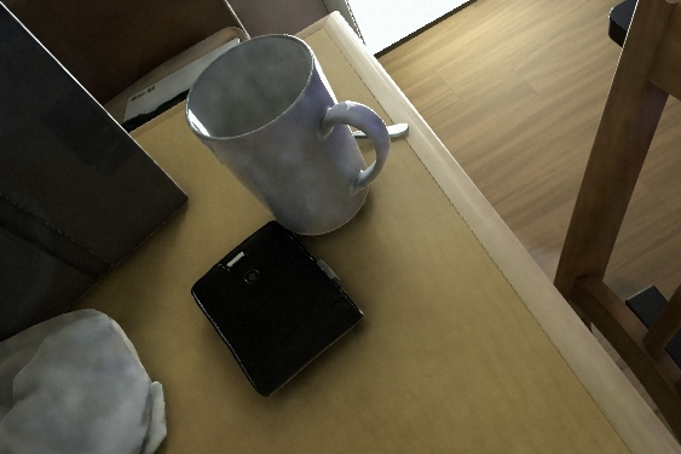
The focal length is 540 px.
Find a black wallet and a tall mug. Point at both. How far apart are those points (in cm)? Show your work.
Black wallet: pixel (283, 306), depth: about 35.9 cm
Tall mug: pixel (275, 116), depth: about 40.3 cm
Difference across the image: about 13.8 cm
Depth difference = 40.3 - 35.9 = 4.4 cm
Total distance = sqrt(difference across the image^2 + depth difference^2) = sqrt(13.8^2 + 4.4^2) = 14.5 cm
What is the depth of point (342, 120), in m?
0.312
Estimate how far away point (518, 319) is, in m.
0.333
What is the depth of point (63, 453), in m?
0.338
